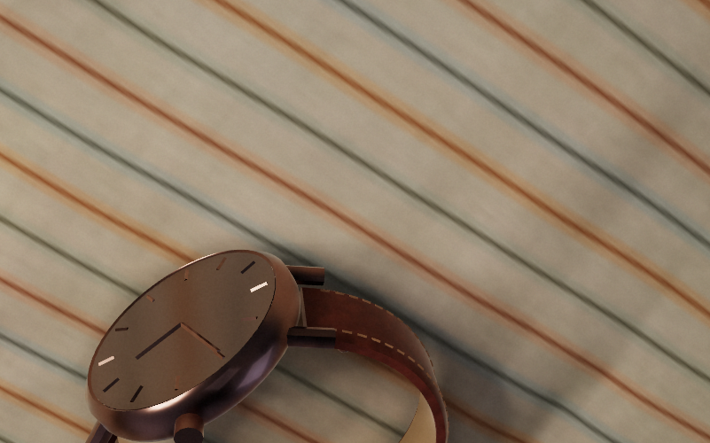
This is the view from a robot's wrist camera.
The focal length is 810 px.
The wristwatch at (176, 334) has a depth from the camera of 11 centimetres.
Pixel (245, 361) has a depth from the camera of 10 centimetres.
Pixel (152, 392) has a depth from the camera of 10 centimetres.
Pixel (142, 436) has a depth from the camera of 10 centimetres.
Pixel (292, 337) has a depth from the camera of 11 centimetres.
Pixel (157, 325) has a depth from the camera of 12 centimetres.
